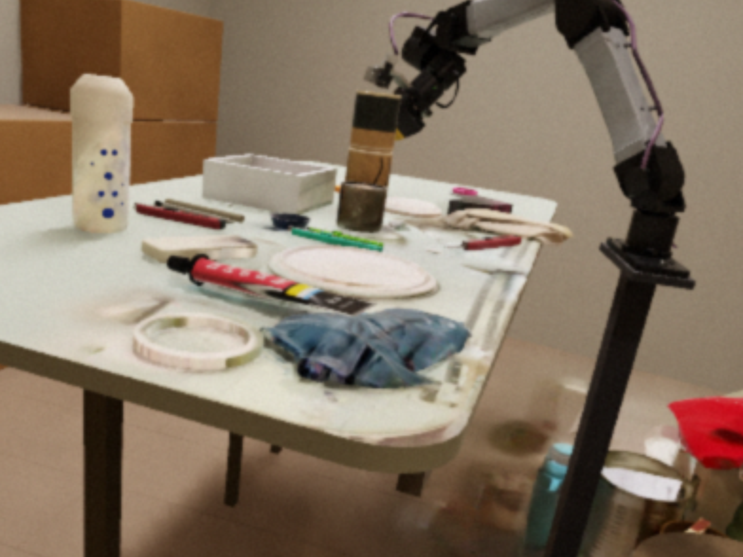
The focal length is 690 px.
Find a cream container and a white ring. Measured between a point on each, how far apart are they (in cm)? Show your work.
Cream container: at (91, 105), depth ≈ 74.6 cm
White ring: at (148, 345), depth ≈ 47.8 cm
Difference in the image plane ≈ 28.5 cm
Depth difference = 74.6 − 47.8 = 26.8 cm
Distance = √(difference in the image plane² + depth difference²) = √(28.5² + 26.8²) = 39.1 cm
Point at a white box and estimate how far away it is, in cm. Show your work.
Position in the image: (275, 188)
Edge pixels: (202, 173), (333, 194)
Span in pixels = √((333 − 202)² + (194 − 173)²) = 133 px
True span ≈ 21.8 cm
Distance from the camera = focal length × true span ÷ span in pixels = 690 × 21.8 ÷ 133 = 113.1 cm
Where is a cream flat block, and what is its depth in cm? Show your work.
Position in the image: (239, 247)
Edge pixels: (142, 251), (257, 246)
Span in pixels = √((257 − 142)² + (251 − 246)²) = 115 px
True span ≈ 12.5 cm
Distance from the camera = focal length × true span ÷ span in pixels = 690 × 12.5 ÷ 115 = 75.0 cm
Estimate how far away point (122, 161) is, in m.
0.79
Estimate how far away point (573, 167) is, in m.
2.96
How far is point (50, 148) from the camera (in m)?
2.27
